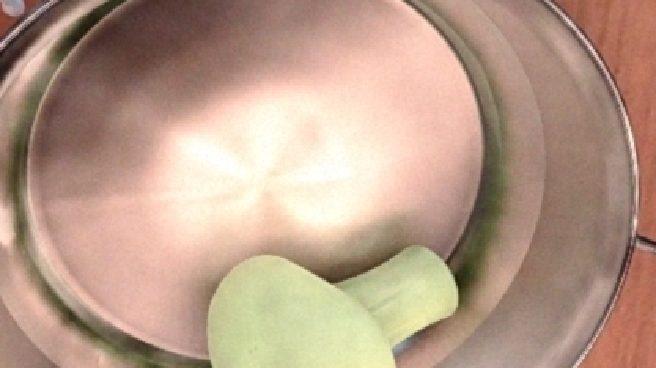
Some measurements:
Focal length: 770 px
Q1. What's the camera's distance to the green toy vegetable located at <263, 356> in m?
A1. Roughly 0.116m.

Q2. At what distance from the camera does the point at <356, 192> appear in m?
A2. 0.136m or so.

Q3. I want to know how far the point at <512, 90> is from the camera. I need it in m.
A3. It's about 0.128m away.

